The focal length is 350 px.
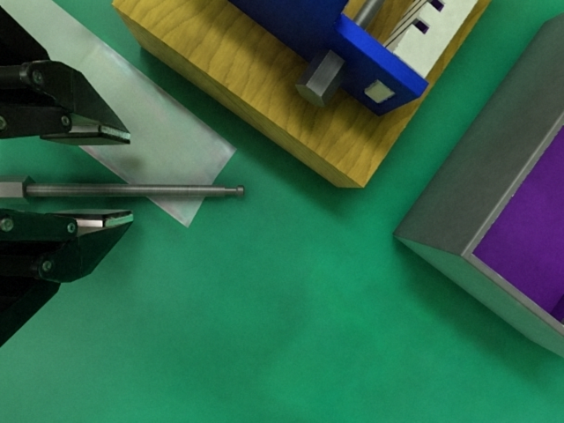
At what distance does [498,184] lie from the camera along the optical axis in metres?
0.14

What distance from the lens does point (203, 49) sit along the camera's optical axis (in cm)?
13.9

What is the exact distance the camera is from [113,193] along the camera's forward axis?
0.556ft

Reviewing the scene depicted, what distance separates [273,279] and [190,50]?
11.9cm

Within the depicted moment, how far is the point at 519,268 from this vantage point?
0.20m

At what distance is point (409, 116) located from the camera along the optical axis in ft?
0.50

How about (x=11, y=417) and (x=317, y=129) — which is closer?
(x=317, y=129)

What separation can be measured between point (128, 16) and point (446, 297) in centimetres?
21.3

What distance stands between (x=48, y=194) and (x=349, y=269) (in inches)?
6.20

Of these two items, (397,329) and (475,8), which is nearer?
(475,8)

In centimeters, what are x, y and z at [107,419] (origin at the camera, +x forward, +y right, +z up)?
(18.5, -9.3, -11.0)

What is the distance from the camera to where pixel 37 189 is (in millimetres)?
164

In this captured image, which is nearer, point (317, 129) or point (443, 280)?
point (317, 129)

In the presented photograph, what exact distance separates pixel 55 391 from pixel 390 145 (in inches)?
8.15

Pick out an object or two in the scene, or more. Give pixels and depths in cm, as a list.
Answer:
- rod [9, 195]: 15.9 cm

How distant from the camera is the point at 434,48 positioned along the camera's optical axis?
0.12m

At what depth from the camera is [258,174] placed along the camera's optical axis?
186mm

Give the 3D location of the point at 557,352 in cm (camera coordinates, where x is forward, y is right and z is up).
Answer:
(19.1, 15.1, -7.8)
